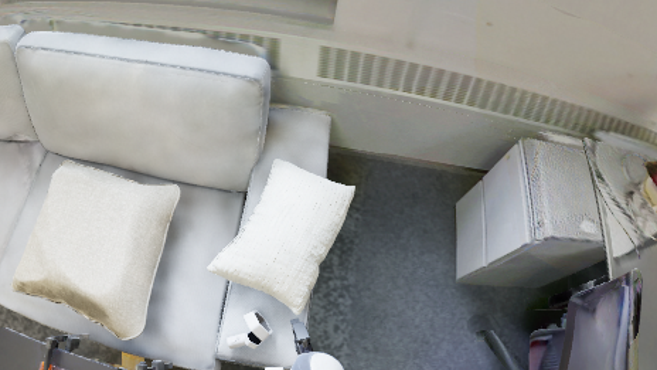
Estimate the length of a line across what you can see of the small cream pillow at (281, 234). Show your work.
Physical size: about 37.9 cm
Edge pixels: (254, 289), (312, 173)
Size in the image = sqrt((312 - 254)^2 + (289 - 173)^2) = 130 px
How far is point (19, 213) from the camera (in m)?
1.179
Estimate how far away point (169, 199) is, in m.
1.144
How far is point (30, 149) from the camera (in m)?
1.312
